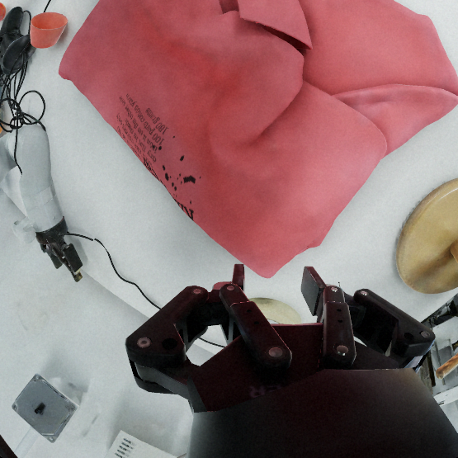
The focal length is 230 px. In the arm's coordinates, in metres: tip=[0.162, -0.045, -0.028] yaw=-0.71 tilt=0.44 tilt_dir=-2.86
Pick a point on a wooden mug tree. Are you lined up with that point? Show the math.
Wooden mug tree: pixel (454, 214)
Spot straight below the gripper: (282, 232)
Error right in the image ≈ 0.190 m
Error up in the image ≈ 0.052 m
Image right, in the arm's axes = (cos(yaw), sin(yaw)) = (cos(-0.71), sin(-0.71)) = (0.758, -0.652)
Image up, in the arm's axes = (-sin(yaw), cos(yaw)) = (0.652, 0.758)
Move = error right × image right + error up × image up = 0.190 × (0.758, -0.652) + 0.052 × (0.652, 0.758) = (0.178, -0.084) m
New position = tip + move = (0.162, -0.045) + (0.178, -0.084) = (0.340, -0.129) m
Length of the move = √(0.178² + (-0.084)²) = 0.197 m
Lined up (within 0.02 m)? 0.197 ≥ 0.02, so no
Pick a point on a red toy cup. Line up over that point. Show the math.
Red toy cup: pixel (52, 37)
Spot straight below the gripper: (282, 232)
Error right in the image ≈ -0.324 m
Error up in the image ≈ 0.249 m
Image right, in the arm's axes = (cos(yaw), sin(yaw)) = (cos(-0.71), sin(-0.71)) = (0.758, -0.652)
Image up, in the arm's axes = (-sin(yaw), cos(yaw)) = (0.652, 0.758)
Move = error right × image right + error up × image up = -0.324 × (0.758, -0.652) + 0.249 × (0.652, 0.758) = (-0.083, 0.400) m
New position = tip + move = (0.162, -0.045) + (-0.083, 0.400) = (0.079, 0.355) m
Length of the move = √((-0.083)² + 0.400²) = 0.409 m
Already lined up (within 0.02 m)? 0.409 ≥ 0.02, so no
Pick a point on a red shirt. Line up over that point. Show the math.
Red shirt: pixel (205, 90)
Spot straight below the gripper: (282, 232)
Error right in the image ≈ -0.080 m
Error up in the image ≈ 0.129 m
Image right, in the arm's axes = (cos(yaw), sin(yaw)) = (cos(-0.71), sin(-0.71)) = (0.758, -0.652)
Image up, in the arm's axes = (-sin(yaw), cos(yaw)) = (0.652, 0.758)
Move = error right × image right + error up × image up = -0.080 × (0.758, -0.652) + 0.129 × (0.652, 0.758) = (0.023, 0.150) m
New position = tip + move = (0.162, -0.045) + (0.023, 0.150) = (0.185, 0.105) m
Length of the move = √(0.023² + 0.150²) = 0.152 m
Already lined up (within 0.02 m)? 0.152 ≥ 0.02, so no
